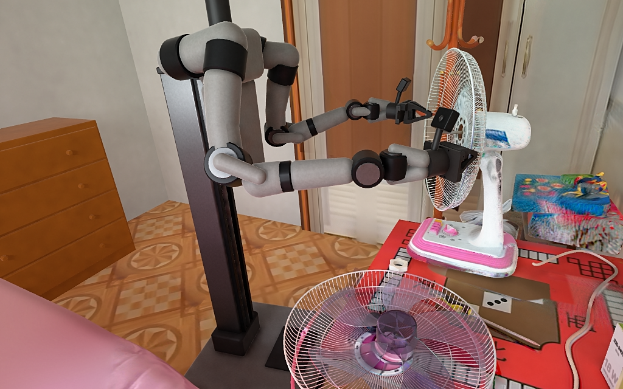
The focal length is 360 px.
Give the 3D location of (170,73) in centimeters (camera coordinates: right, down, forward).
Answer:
(-32.8, -28.1, 84.1)

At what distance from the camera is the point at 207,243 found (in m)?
1.202

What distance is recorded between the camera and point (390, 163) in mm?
711

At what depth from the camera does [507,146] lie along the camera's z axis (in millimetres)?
945

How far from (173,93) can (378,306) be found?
2.596 feet

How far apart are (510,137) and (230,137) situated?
701mm

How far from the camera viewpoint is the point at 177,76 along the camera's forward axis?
0.846 m

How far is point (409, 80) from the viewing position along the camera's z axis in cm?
116.7

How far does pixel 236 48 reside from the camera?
0.739m

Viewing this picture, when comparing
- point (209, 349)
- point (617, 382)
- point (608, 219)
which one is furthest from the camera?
point (209, 349)

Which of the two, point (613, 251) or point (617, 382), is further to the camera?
point (613, 251)

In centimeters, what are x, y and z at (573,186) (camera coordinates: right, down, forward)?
(91.3, -2.9, 126.0)

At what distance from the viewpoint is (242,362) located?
1.328m

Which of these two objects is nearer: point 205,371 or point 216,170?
point 216,170

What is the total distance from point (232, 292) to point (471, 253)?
788 mm

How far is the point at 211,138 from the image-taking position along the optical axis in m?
0.734

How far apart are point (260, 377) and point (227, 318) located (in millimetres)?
234
